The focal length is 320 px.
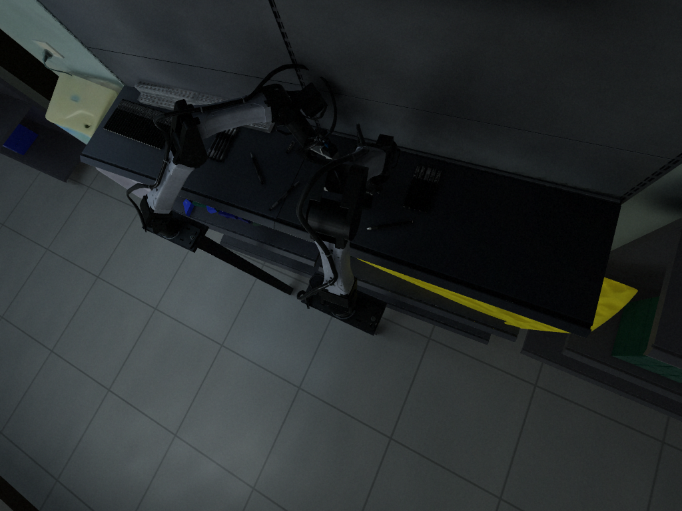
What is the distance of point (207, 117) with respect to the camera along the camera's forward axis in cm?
73.3

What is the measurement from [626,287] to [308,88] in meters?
1.21

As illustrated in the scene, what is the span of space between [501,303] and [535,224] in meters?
0.24

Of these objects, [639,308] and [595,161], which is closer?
[595,161]

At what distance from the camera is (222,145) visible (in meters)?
1.13

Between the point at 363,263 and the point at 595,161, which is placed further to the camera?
the point at 363,263

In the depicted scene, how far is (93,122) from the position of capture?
4.811 feet

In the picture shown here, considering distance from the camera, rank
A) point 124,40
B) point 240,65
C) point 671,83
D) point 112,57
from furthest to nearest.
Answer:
point 112,57 → point 124,40 → point 240,65 → point 671,83

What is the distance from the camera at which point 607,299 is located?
1.12m

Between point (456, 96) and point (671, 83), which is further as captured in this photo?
point (456, 96)

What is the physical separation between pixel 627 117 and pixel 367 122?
1.976ft

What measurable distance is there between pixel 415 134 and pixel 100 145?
1.21 m

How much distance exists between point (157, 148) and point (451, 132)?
1038 millimetres

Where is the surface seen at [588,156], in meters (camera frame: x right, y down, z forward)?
(0.592, -0.236, 0.764)

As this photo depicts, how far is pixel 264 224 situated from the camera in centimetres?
103.8

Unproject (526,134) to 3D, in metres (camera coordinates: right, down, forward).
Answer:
(0.449, -0.293, 0.774)

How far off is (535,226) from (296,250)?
38.23 inches

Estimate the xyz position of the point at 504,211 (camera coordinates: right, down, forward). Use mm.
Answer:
(457, -122, 893)

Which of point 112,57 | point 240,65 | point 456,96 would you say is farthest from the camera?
point 112,57

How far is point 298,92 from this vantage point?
2.756ft

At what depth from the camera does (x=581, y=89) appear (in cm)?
61.8

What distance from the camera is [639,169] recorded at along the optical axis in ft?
2.44

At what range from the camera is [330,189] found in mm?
572
